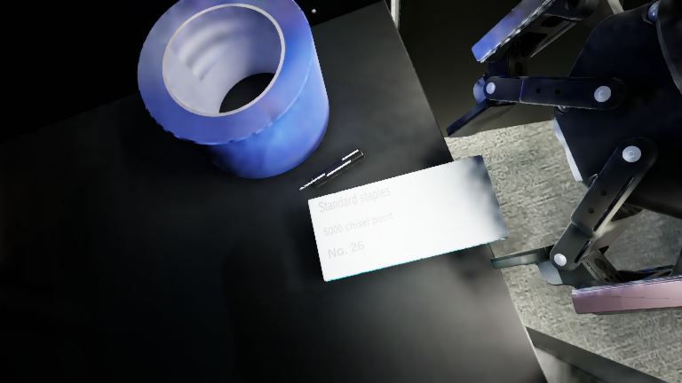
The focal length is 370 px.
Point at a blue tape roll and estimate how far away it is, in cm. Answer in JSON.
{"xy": [265, 42], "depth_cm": 26.2}
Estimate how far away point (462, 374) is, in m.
0.241
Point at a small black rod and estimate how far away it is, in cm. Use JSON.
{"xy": [328, 175], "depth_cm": 27.2}
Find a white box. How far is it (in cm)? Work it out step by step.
Pixel: (445, 198)
Opposite edges: (316, 240), (495, 195)
Span in the image = √((495 - 316)² + (240 - 195)²) = 185 px
Actual span ≈ 10.9 cm
Distance = focal length × actual span / span in the image = 370 × 10.9 / 185 = 21.8 cm
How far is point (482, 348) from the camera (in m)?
0.243
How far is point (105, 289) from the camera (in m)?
0.283
